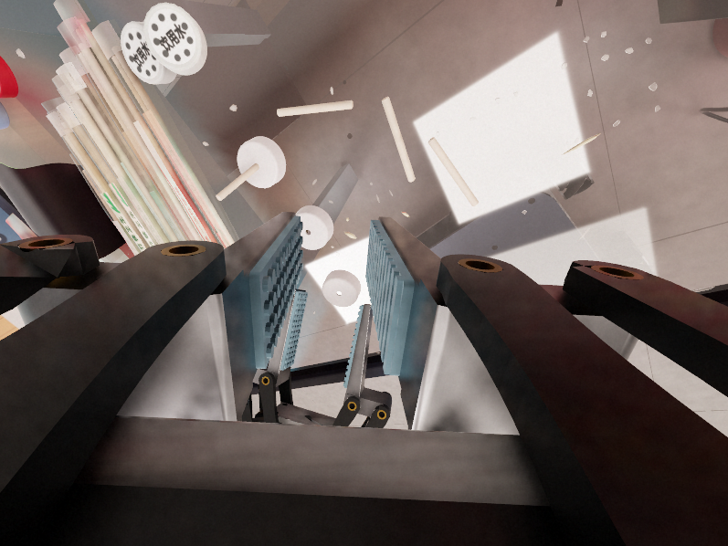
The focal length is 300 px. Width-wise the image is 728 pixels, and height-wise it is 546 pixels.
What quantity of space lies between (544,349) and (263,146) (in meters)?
0.196

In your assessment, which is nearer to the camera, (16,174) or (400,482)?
(400,482)

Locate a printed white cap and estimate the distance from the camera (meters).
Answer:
[179,44], 0.160 meters

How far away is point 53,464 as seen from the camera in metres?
0.014

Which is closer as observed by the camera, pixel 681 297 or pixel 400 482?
pixel 400 482

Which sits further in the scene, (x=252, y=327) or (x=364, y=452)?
(x=252, y=327)

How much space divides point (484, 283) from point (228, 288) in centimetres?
3.5

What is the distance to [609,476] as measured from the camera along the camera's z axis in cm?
1.5

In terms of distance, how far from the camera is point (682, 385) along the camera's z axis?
1183mm

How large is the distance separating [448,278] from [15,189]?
0.363m

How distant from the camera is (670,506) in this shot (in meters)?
0.014

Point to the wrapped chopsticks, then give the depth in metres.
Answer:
[130,179], 0.215 metres

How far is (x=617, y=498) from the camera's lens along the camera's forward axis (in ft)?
0.047

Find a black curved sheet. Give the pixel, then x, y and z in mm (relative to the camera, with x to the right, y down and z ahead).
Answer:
(62, 191), at (-246, -65, 226)

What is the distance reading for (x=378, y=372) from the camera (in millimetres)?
281

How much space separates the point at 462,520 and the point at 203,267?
0.036 meters

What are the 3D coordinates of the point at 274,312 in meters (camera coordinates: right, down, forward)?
(-0.021, 0.009, 0.067)

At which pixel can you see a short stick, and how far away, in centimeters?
(465, 188), 18.2 centimeters

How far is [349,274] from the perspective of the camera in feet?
0.774

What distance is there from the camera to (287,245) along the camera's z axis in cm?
7.9

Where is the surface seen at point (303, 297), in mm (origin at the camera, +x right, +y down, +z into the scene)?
(-49, 20, 229)
